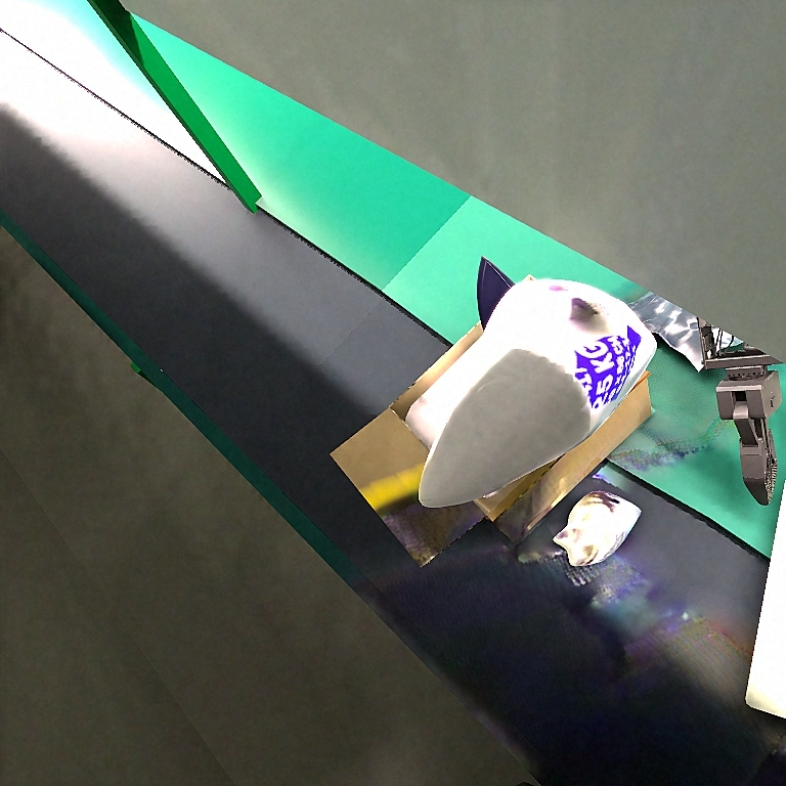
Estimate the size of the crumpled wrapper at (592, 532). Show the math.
Real size ≈ 12.0 cm
Endpoints: (571, 564), (617, 496)
Size in the image = √((617 - 571)² + (564 - 496)²) = 82 px
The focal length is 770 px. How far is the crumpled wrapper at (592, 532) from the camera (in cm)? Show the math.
Depth = focal length · real size / size in the image = 770 · 12.0 / 82 = 112.7 cm
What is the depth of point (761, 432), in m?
0.970
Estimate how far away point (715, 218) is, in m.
0.561
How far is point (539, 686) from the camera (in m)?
1.067
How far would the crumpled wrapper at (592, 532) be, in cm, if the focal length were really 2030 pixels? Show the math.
Depth = focal length · real size / size in the image = 2030 · 12.0 / 82 = 297.1 cm
